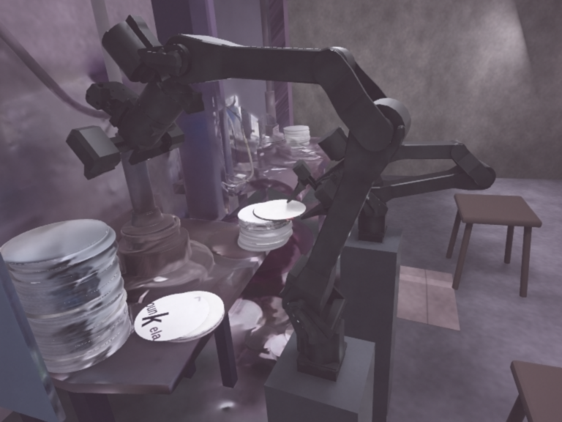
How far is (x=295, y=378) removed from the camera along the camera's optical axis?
54.7 centimetres

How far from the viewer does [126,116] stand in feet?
1.69

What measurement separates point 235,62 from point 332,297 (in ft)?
1.19

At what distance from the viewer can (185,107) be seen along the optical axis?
18.77 inches

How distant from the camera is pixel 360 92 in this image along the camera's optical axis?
36.2 cm

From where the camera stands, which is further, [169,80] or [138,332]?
[138,332]

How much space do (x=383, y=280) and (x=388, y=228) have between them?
15.8 cm

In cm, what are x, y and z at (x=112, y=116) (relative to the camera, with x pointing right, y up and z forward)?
(-24.1, 13.5, 51.8)

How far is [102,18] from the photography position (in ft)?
2.12

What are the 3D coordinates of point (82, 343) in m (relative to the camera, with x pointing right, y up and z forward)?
(-0.313, -0.208, 0.571)

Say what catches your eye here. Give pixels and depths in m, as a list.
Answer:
- ribbed cylinder (74, 282): 0.537 m
- plain white lid (267, 209): 0.952 m

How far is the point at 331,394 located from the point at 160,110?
0.46 metres

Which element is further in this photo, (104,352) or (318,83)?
(104,352)

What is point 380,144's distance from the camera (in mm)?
371

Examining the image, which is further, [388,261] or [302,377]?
[388,261]

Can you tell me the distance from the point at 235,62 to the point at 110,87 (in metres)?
0.22

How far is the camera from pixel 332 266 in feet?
1.56

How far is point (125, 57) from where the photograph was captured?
1.550ft
